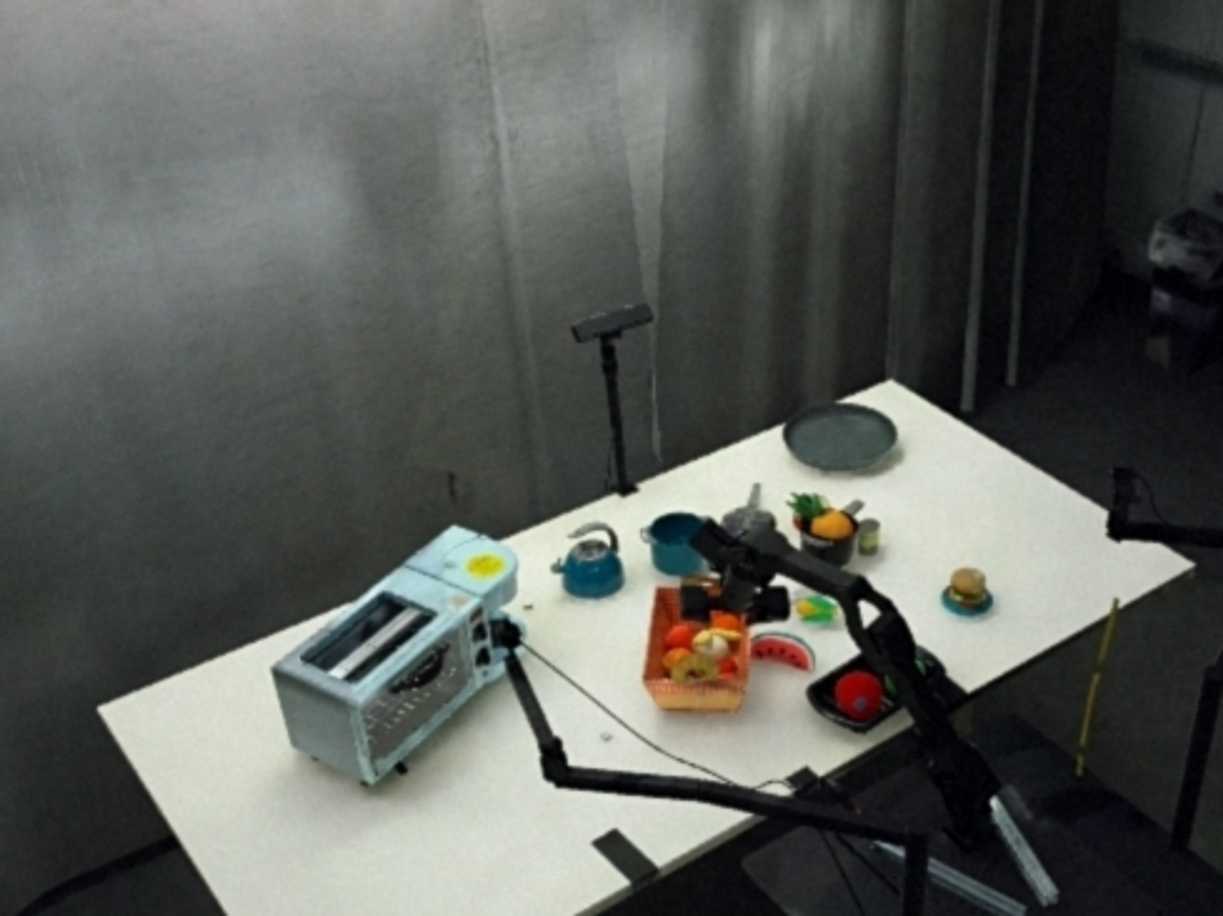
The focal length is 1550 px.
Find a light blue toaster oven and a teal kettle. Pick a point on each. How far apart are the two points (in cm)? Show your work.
Light blue toaster oven: at (366, 681), depth ≈ 247.7 cm
Teal kettle: at (606, 584), depth ≈ 296.0 cm
Gap across the image ≈ 35.3 cm
Depth gap = 296.0 − 247.7 = 48.3 cm
Total distance = √(gap across the image² + depth gap²) = √(35.3² + 48.3²) = 59.8 cm
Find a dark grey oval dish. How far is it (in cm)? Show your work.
Position in the image: (874, 436)
Edge pixels: (783, 437), (897, 437)
Size in pixels = 897 − 783 = 114 px
Real size ≈ 25.1 cm
Depth = focal length × real size / size in pixels = 1550 × 25.1 / 114 = 341.3 cm
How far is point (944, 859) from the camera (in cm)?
248.8
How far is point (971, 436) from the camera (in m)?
3.44
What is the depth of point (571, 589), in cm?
296.9
